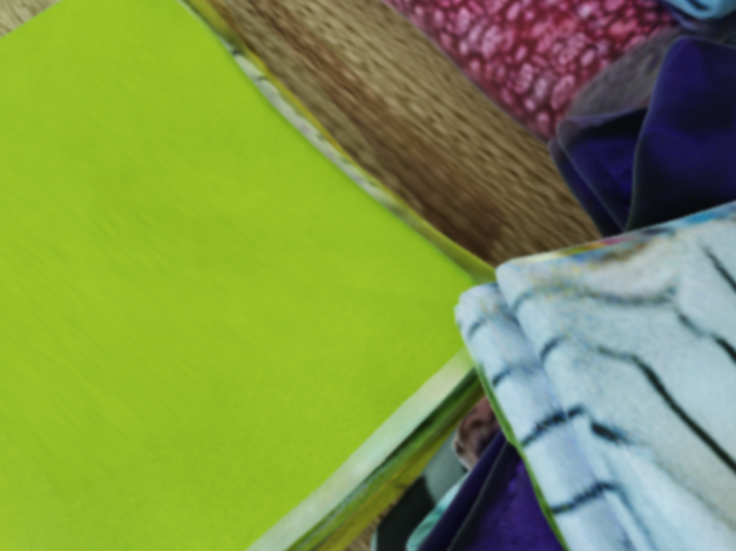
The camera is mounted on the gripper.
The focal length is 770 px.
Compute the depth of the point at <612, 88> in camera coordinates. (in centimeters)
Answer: Roughly 36.0 cm from the viewpoint.
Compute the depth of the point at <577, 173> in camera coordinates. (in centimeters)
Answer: Roughly 35.0 cm from the viewpoint.
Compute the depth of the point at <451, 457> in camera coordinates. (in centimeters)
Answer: Roughly 30.9 cm from the viewpoint.
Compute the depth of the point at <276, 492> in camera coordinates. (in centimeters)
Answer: Roughly 27.7 cm from the viewpoint.
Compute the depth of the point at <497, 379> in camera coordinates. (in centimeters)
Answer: Roughly 21.8 cm from the viewpoint.
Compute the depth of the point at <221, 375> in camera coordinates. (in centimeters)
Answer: Roughly 30.8 cm from the viewpoint.
